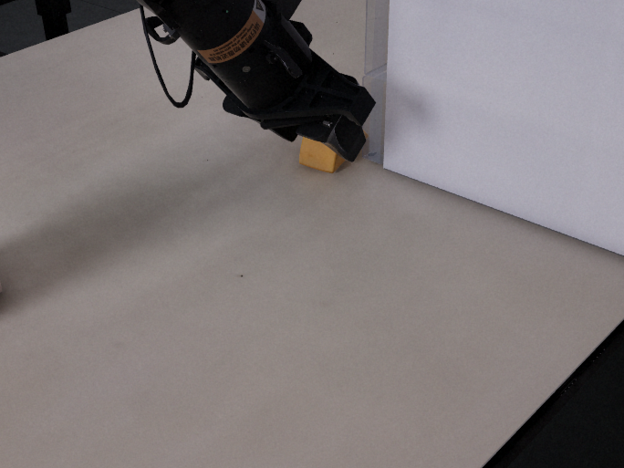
Question: Tell me the distance from the viewpoint to the point at (x=458, y=388).
Answer: 50.1 cm

Question: How much depth separates the point at (x=299, y=102) from the point at (x=138, y=95)?
Answer: 21.7 cm

Question: How much distance lies between the point at (x=299, y=102) and the point at (x=458, y=388), point to point?
Answer: 23.9 cm

Question: How far does the point at (x=424, y=99) sit from the point at (x=601, y=305)?
Answer: 19.7 cm

Question: Depth reading at the point at (x=424, y=99)?
Answer: 65.9 cm

Question: Quick check: how far is the point at (x=138, y=95) from the point at (x=5, y=159)?
Answer: 15.7 cm

